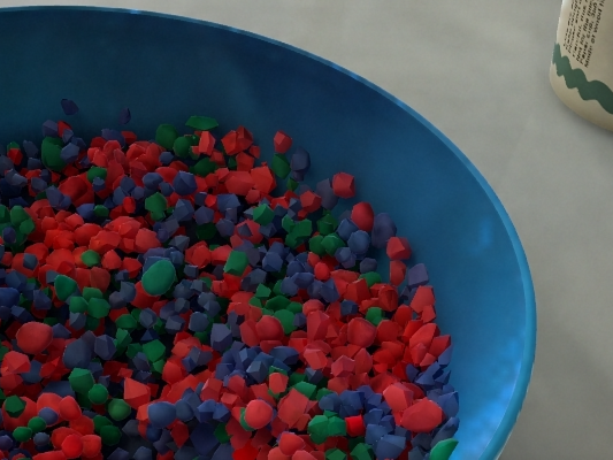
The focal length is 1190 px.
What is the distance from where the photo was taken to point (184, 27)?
293mm

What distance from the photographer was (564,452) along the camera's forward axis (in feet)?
0.947

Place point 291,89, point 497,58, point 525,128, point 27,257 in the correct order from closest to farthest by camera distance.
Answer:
1. point 27,257
2. point 291,89
3. point 525,128
4. point 497,58

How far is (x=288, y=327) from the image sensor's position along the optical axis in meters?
0.265

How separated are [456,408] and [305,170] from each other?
0.266ft

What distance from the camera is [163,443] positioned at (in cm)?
25.3

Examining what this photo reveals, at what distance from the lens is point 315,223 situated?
0.293 m

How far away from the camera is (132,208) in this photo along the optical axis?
281mm

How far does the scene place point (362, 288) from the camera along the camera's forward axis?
0.271 meters

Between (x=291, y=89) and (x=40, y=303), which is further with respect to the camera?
(x=291, y=89)

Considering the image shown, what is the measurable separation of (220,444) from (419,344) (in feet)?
0.155

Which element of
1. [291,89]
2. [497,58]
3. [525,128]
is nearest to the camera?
[291,89]

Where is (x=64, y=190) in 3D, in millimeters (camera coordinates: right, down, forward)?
(-58, -9, 284)

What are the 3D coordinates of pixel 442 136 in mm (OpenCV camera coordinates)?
(31, -21, 267)

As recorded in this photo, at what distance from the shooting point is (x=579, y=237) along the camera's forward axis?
35.4 cm

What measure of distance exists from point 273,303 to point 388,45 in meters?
0.176

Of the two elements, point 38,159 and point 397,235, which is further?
point 38,159

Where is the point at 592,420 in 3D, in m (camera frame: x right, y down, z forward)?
(0.072, 0.048, 0.298)

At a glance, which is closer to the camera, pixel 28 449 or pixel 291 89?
pixel 28 449

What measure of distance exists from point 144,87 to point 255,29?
0.426 feet

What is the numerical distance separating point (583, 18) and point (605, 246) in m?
0.081

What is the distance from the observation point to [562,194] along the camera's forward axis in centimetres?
36.9

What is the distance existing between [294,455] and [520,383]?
0.150ft
